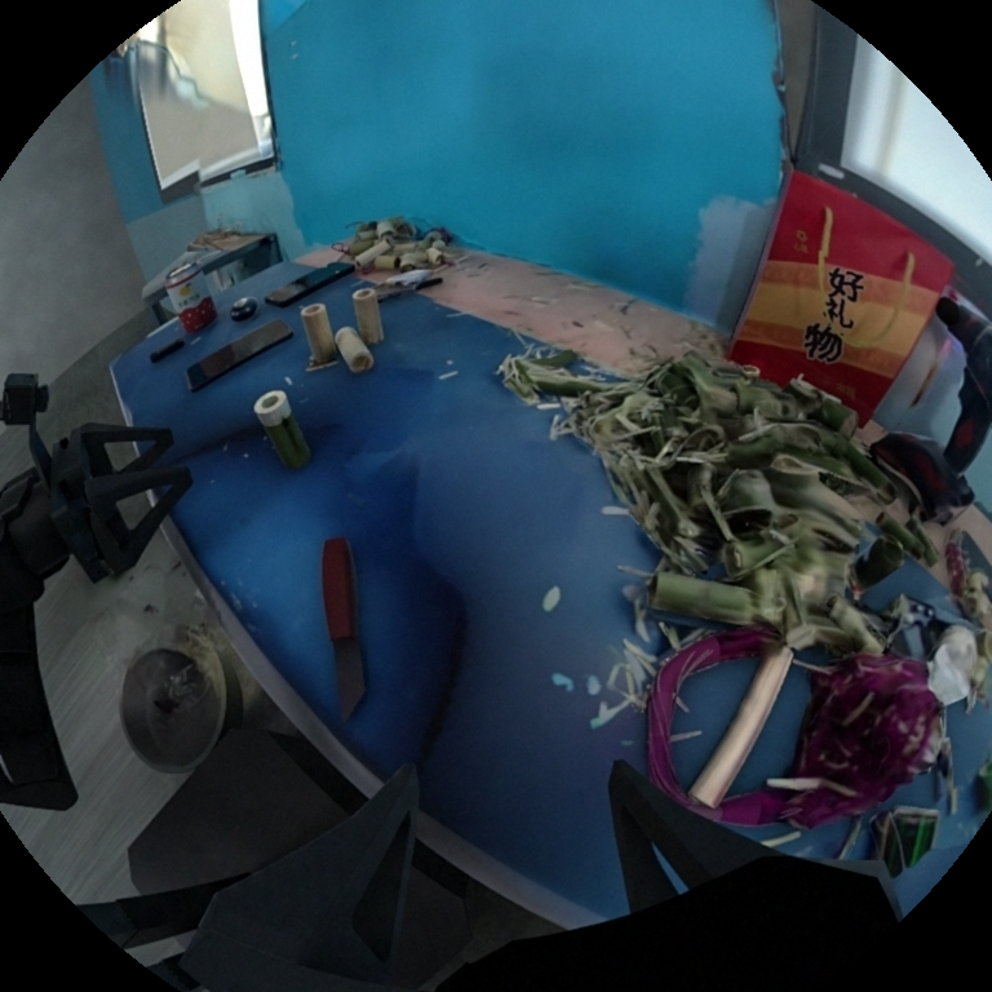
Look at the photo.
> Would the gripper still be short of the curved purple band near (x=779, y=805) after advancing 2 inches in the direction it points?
no
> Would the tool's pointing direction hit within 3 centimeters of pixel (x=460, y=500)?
no
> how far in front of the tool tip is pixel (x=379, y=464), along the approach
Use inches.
roughly 9.0 inches
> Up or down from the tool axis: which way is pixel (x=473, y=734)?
down
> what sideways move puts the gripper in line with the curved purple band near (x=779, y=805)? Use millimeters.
154 millimeters to the right
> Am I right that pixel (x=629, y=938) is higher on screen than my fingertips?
no
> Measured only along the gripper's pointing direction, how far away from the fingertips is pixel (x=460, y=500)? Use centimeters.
roughly 20.3 centimeters
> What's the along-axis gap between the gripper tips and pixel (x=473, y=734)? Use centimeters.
roughly 8.5 centimeters
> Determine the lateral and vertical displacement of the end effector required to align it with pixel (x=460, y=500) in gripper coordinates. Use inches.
1.2 inches to the left and 1.9 inches up
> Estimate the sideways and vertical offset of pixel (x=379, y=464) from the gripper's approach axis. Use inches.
3.9 inches to the left and 2.9 inches up
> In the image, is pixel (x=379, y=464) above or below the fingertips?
above
